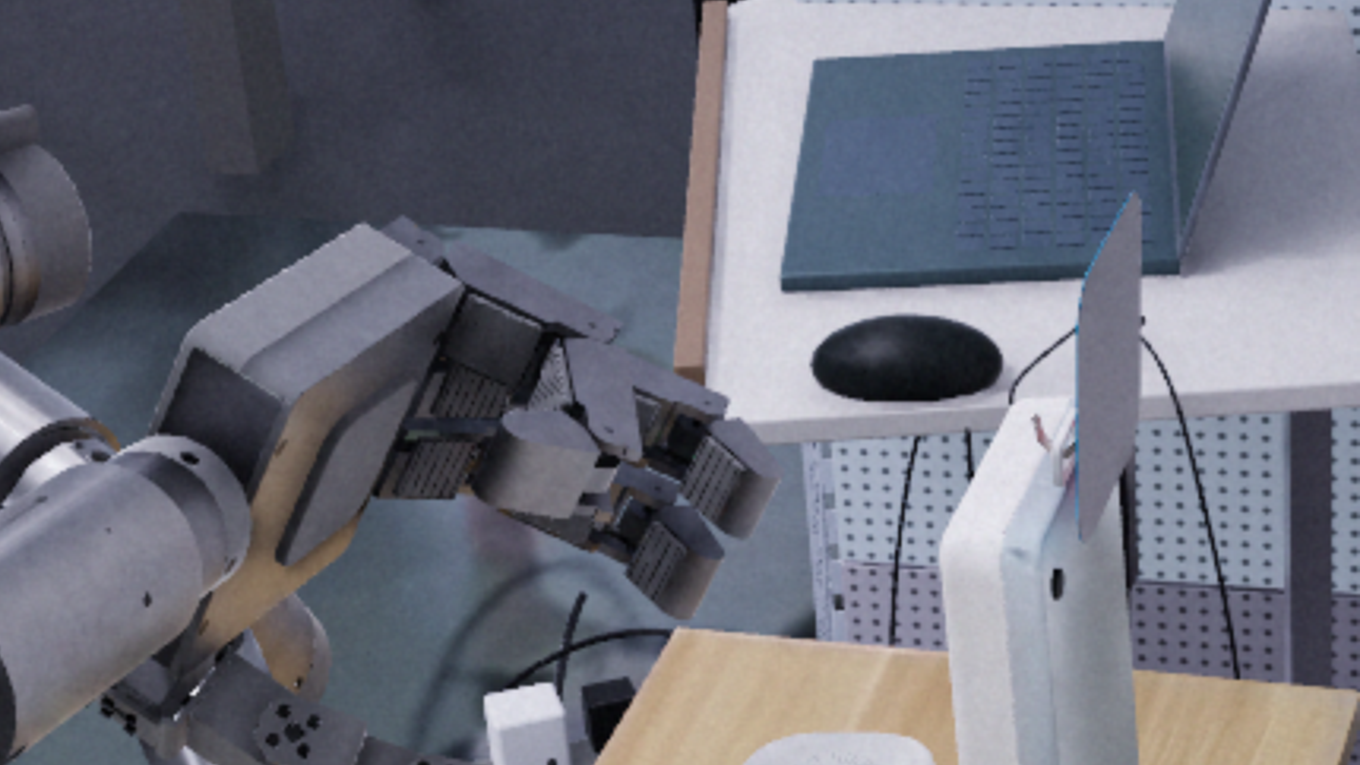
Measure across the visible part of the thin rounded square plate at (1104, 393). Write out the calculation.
Actual size ~ 8.6 cm
Edge pixels: (1090, 540), (1123, 206)
Apparent size = sqrt((1123 - 1090)**2 + (540 - 206)**2) = 336 px
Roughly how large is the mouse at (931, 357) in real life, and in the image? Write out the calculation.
Actual size ~ 9.6 cm
Edge pixels: (813, 357), (1002, 357)
Apparent size = 1002 - 813 = 189 px
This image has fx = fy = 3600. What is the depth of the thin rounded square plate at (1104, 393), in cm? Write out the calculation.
Distance = focal length * actual size / apparent size = 3600 * 8.6 / 336 = 92.1 cm
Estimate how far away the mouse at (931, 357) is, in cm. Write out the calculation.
Distance = focal length * actual size / apparent size = 3600 * 9.6 / 189 = 182.9 cm
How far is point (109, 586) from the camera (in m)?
0.85
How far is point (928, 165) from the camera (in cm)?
205.3
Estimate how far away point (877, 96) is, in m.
2.15
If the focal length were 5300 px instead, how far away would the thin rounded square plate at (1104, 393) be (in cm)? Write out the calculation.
Distance = focal length * actual size / apparent size = 5300 * 8.6 / 336 = 135.7 cm
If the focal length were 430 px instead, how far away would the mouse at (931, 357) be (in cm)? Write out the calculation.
Distance = focal length * actual size / apparent size = 430 * 9.6 / 189 = 21.8 cm
